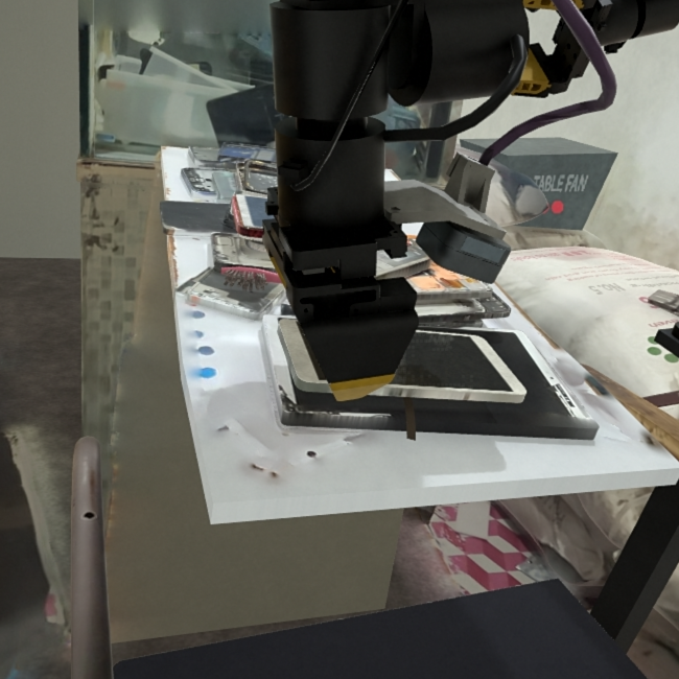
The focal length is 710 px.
[request] how far apart the surface at 453,98 and the white phone at 477,375
(Unit: centimeters) Number only.
[reply] 16.9
[request] quick check: the grey clip at 672,301 or the surface at 309,186 closer to cam?
[reply] surface at 309,186
[request] Under 24 cm from the camera, the pink brush at 231,276? True or false?
[reply] False
[request] distance the pink brush at 231,276 and the grey clip at 672,301
(Unit: centimeters) Number only.
[reply] 102.5
[request] Do you think the white phone at 477,375 or the surface at 359,313 is closer to the camera?
[reply] surface at 359,313
